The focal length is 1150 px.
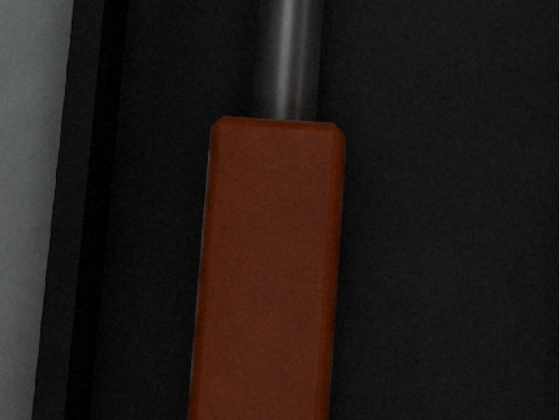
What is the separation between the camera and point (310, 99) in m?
0.141

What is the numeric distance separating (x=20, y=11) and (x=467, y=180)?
67mm

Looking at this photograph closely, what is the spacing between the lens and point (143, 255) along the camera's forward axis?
0.154 m

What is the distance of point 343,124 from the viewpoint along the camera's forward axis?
15.3 cm

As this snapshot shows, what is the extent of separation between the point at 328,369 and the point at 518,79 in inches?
1.90

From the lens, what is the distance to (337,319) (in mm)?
152

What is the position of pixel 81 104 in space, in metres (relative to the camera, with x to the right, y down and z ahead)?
(-0.024, -0.013, 0.142)

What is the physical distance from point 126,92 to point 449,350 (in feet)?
0.181

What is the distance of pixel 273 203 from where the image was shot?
133mm

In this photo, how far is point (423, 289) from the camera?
0.151 meters

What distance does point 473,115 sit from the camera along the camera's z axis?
15.2 centimetres

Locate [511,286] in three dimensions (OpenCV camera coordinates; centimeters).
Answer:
(3.0, 1.0, 15.1)

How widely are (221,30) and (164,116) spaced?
0.014 meters

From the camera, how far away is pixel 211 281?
0.437ft

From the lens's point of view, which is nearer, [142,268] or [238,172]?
[238,172]
